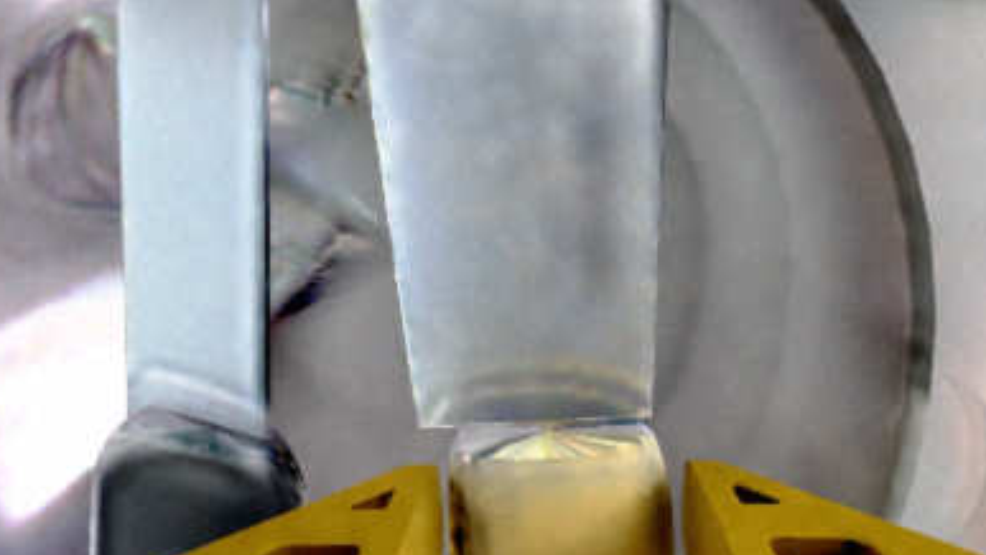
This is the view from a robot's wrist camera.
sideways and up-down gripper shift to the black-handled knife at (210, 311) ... left by 5.6 cm / up by 1.9 cm
